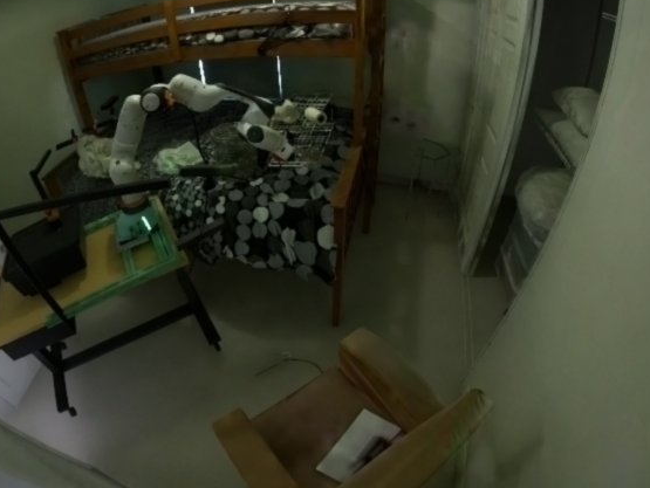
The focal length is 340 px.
Query: What's the depth of pixel (159,327) in this frame? Tell me briefly.
Result: 1.79 metres, roughly.
Query: What's the depth of pixel (93,339) in this frame? Tell me briefly.
Result: 1.87 metres, roughly.
Query: What's the depth of pixel (377,291) in this frame? Tell me briefly.
Result: 2.22 metres, roughly.
